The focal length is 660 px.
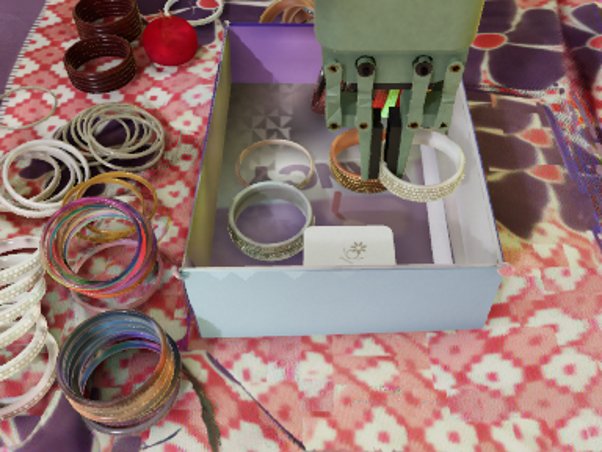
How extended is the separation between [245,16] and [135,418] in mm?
479

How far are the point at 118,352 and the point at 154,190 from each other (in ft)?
0.457

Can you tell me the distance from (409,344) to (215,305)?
13.6cm

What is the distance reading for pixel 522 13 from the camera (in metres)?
0.713

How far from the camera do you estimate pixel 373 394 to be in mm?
428

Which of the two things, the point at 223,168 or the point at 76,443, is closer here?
the point at 76,443

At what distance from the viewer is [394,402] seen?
0.424 meters

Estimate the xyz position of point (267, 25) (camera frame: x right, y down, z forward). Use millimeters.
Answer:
(-30, -181, 595)

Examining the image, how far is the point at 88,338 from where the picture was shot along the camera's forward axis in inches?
16.79

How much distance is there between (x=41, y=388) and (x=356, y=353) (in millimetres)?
207

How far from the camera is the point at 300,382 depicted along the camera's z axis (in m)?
0.435

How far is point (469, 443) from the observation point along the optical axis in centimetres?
40.5

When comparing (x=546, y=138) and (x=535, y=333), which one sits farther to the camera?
(x=546, y=138)

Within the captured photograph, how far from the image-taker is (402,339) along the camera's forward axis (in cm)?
45.4

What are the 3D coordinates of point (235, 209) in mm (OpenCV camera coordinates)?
(-51, -13, 512)

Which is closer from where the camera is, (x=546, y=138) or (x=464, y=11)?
(x=464, y=11)

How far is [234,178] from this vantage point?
55.5 cm

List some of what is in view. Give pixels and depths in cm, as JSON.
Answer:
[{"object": "red rounded ball", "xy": [168, 44], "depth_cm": 63.8}, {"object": "single wide white bangle", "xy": [453, 184], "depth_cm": 45.9}]
